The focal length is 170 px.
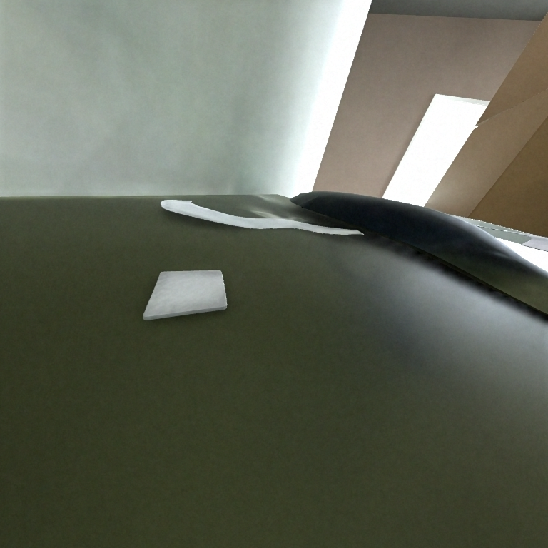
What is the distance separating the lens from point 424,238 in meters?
0.196

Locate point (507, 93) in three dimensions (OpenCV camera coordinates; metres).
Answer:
(0.798, -0.615, 0.582)

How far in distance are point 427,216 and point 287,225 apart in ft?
0.590

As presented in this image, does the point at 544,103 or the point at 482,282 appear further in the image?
the point at 544,103

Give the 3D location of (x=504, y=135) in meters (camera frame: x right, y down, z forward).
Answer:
(0.707, -0.427, 0.524)

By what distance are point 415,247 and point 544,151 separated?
2.056 feet

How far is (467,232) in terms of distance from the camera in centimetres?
19.3

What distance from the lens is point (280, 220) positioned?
0.703 ft

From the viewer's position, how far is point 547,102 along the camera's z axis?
0.425 metres

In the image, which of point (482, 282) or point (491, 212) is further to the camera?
point (491, 212)

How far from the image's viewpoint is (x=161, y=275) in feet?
0.245

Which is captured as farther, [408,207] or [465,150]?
[465,150]

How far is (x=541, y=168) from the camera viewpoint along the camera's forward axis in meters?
0.439

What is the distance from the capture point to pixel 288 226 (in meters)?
0.203

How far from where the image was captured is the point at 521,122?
1.567ft

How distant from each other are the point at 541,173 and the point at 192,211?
84.5 centimetres

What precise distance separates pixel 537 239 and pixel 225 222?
1.108 feet
